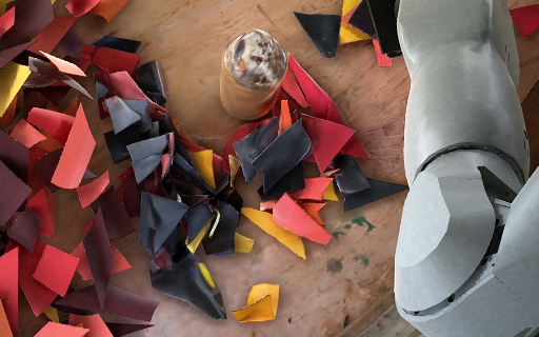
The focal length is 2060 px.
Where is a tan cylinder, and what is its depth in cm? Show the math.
Pixel: (259, 76)
Edges: (221, 63), (280, 85)
Apparent size = √((280 - 221)² + (85 - 63)²) = 63 px
Actual size ≈ 6.6 cm
Distance = focal length · actual size / apparent size = 2060 · 6.6 / 63 = 215.8 cm
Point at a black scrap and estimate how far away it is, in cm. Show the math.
Pixel: (282, 187)
Edges: (262, 199), (304, 173)
Apparent size = √((304 - 262)² + (199 - 173)²) = 49 px
Actual size ≈ 5.4 cm
Distance = focal length · actual size / apparent size = 2060 · 5.4 / 49 = 227.0 cm
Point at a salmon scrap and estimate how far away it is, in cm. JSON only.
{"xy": [313, 189], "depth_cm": 219.3}
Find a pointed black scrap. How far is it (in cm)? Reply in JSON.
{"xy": [381, 192], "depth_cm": 220.3}
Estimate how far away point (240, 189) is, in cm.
219.7
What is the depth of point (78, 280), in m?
2.131
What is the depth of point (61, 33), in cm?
227.2
